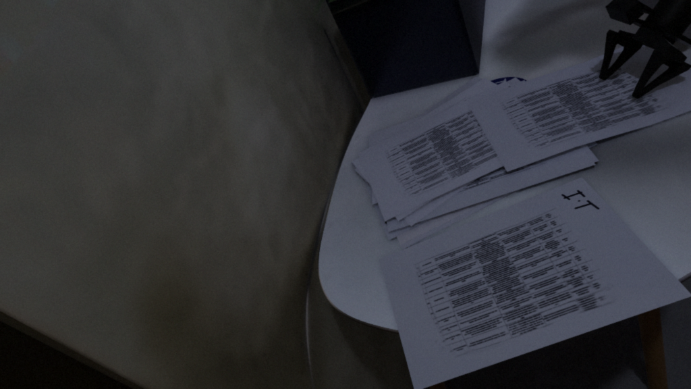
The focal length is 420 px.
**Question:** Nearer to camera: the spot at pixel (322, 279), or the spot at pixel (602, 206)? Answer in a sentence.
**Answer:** Of the two, the spot at pixel (322, 279) and the spot at pixel (602, 206), the one nearest the camera is the spot at pixel (602, 206).

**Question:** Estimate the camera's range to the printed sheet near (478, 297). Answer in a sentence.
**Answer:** In this image, the depth of the printed sheet near (478, 297) is roughly 0.567 meters.

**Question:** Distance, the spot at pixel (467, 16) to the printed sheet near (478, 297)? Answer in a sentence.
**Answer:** The Euclidean distance from the spot at pixel (467, 16) to the printed sheet near (478, 297) measures 0.599 meters.

